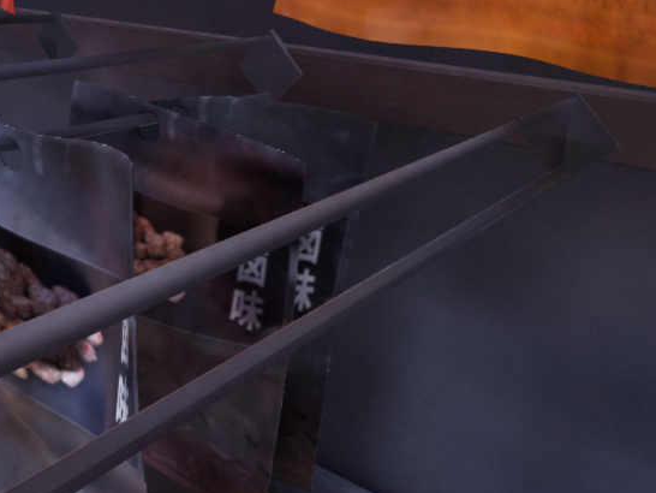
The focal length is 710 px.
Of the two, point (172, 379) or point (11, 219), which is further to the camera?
point (172, 379)

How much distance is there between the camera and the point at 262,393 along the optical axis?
14.83 inches

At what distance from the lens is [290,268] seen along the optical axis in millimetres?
336

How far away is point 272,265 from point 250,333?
1.75 inches

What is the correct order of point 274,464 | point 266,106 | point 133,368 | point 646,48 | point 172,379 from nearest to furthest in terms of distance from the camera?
point 646,48, point 133,368, point 266,106, point 172,379, point 274,464

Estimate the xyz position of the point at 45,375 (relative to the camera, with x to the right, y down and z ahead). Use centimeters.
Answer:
(-12.4, 5.7, 30.8)

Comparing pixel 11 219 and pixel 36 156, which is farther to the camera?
pixel 11 219

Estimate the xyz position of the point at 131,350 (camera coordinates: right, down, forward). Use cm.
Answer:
(-7.6, 4.0, 27.2)

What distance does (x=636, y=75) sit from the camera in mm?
203

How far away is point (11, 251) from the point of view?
0.303 meters

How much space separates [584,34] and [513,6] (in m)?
0.026

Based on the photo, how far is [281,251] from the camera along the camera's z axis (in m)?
0.333

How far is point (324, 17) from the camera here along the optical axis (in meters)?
0.258

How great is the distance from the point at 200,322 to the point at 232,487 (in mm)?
104

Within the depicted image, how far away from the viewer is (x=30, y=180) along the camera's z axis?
282mm

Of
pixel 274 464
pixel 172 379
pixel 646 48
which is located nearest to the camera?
pixel 646 48

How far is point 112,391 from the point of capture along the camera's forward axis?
0.293m

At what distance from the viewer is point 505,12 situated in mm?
228

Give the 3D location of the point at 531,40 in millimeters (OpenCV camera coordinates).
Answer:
(64, -65, 224)

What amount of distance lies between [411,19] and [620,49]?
0.229ft

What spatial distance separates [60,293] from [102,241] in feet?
0.128

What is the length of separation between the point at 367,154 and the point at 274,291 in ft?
0.263

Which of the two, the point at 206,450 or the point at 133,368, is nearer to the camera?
the point at 133,368
